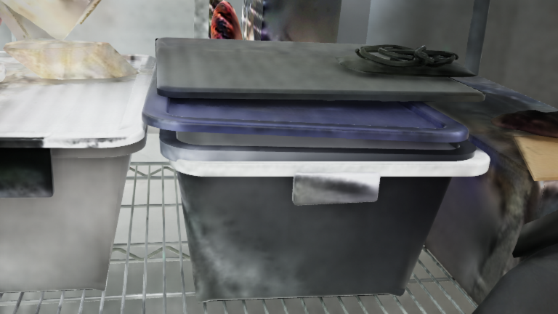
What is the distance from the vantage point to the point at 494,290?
436 mm

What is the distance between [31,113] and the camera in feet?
1.88

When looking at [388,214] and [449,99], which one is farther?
[449,99]

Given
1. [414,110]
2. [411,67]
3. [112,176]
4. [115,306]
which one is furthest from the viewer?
[115,306]

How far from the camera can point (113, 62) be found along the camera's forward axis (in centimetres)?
72.8

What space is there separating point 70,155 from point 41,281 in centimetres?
15.9

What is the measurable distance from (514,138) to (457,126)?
9.2 centimetres

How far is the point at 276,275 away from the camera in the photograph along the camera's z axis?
0.58 meters

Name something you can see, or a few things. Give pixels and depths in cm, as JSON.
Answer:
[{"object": "dark grey slab", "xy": [312, 78], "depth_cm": 64.6}]

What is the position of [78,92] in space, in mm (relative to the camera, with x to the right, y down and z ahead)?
(-227, -73, 666)

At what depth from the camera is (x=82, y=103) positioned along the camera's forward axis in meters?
0.62

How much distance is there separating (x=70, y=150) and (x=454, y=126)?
34.1cm

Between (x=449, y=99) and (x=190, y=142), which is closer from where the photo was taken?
(x=190, y=142)

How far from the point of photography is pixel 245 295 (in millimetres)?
590

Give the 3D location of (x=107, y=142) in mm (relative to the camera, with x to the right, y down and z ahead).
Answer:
(-141, -12, 485)

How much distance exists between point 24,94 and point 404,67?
42.6 cm

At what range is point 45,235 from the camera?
55.4 centimetres

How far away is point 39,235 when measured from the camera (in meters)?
0.55
